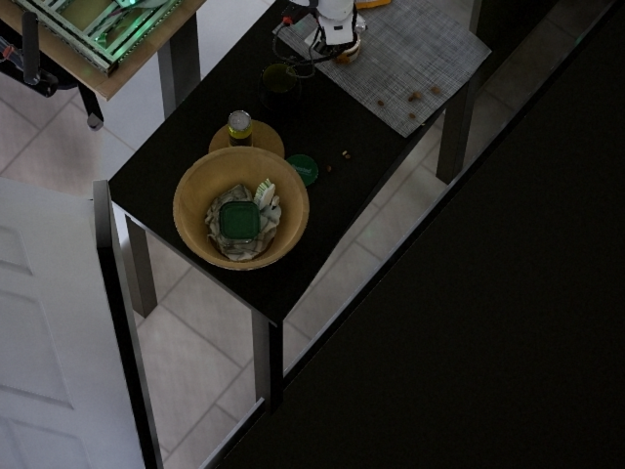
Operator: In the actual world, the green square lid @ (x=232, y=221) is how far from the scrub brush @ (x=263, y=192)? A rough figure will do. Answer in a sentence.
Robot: The estimated distance from the scrub brush @ (x=263, y=192) to the green square lid @ (x=232, y=221) is 0.1 m.
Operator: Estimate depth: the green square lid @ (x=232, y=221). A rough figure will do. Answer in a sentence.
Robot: The image puts the green square lid @ (x=232, y=221) at a depth of 4.5 m.
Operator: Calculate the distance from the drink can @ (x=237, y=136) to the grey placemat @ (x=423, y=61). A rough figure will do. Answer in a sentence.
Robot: The distance separating the drink can @ (x=237, y=136) and the grey placemat @ (x=423, y=61) is roughly 0.5 m.
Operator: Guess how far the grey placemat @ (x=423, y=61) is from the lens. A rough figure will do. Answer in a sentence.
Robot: The z-distance from the camera to the grey placemat @ (x=423, y=61) is 4.8 m.
